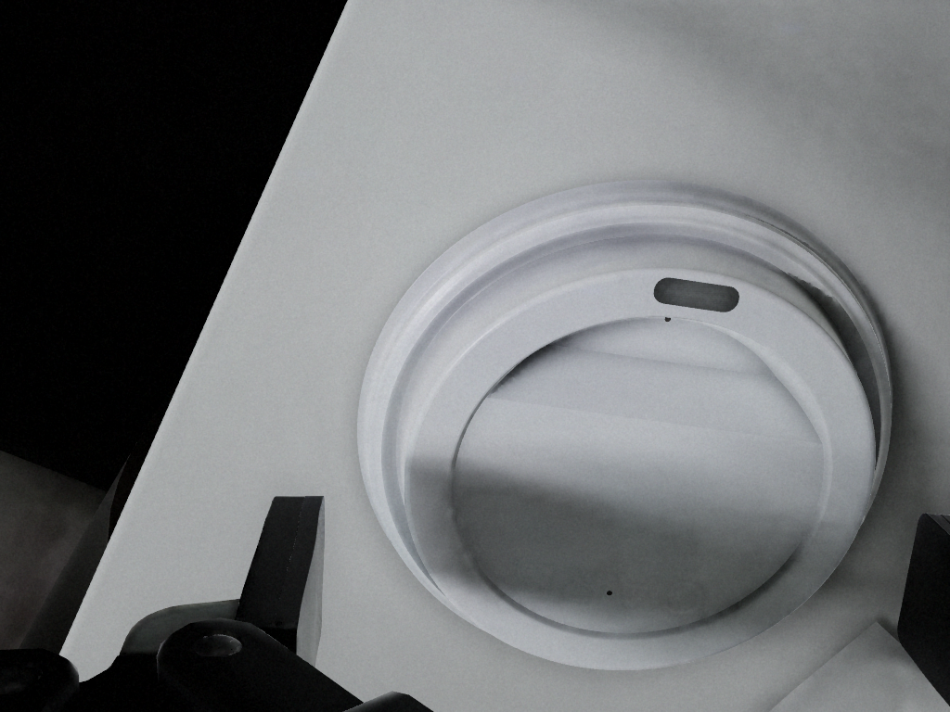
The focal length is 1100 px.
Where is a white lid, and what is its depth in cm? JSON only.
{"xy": [495, 410], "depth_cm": 17.0}
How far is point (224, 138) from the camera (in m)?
1.030
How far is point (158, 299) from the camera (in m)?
1.095
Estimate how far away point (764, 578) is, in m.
0.186
